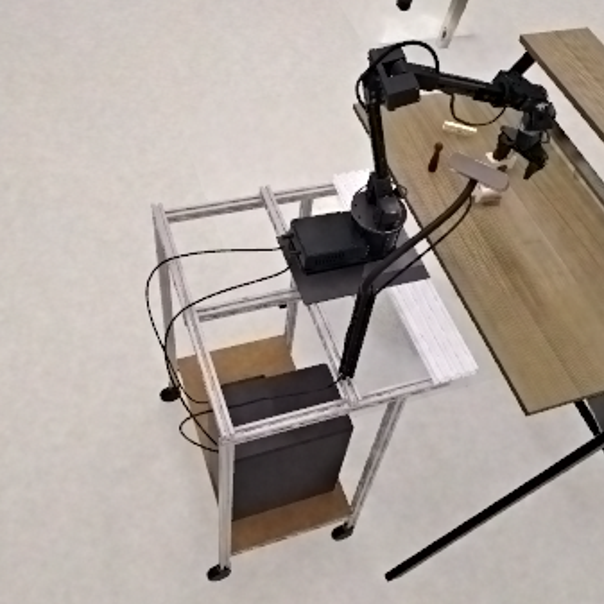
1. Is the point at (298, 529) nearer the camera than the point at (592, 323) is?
No.
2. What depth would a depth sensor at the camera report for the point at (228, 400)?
Around 141 centimeters.
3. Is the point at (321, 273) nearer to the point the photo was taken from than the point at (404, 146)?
Yes.
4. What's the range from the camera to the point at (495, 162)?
About 149 centimeters.
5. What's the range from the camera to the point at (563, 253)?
Around 139 centimeters.
